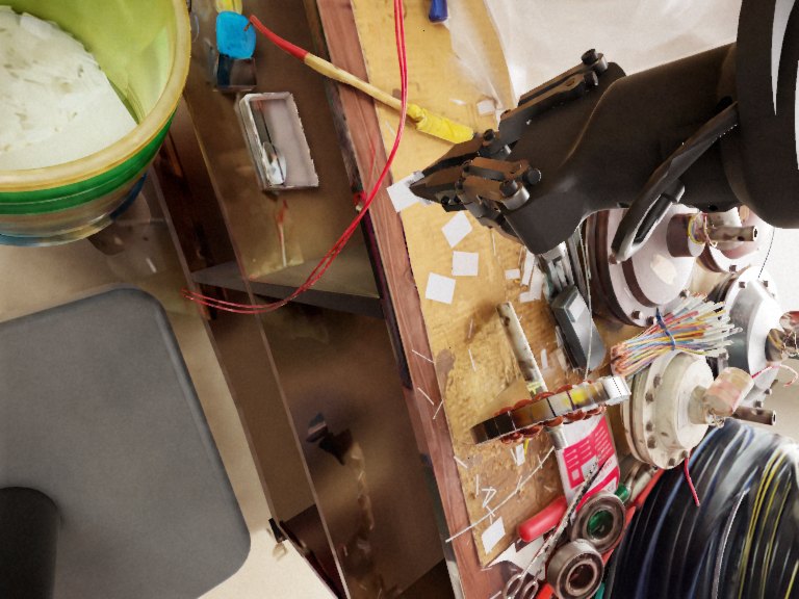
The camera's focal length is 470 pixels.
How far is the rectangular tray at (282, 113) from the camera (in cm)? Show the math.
True span ~ 7.8 cm
Edges: (251, 148), (304, 133)
Span in pixels = sqrt((304 - 251)**2 + (148 - 133)**2) = 55 px
Distance from the camera = focal length * true span / span in pixels = 470 * 7.8 / 55 = 66.7 cm
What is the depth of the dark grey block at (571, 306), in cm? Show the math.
True span ~ 3.6 cm
Edges: (549, 314), (584, 302)
Span in pixels = sqrt((584 - 549)**2 + (314 - 302)**2) = 37 px
Distance from the camera = focal length * true span / span in pixels = 470 * 3.6 / 37 = 45.7 cm
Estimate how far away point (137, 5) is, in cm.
45.1
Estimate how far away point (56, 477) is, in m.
0.702
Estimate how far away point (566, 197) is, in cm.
17.8
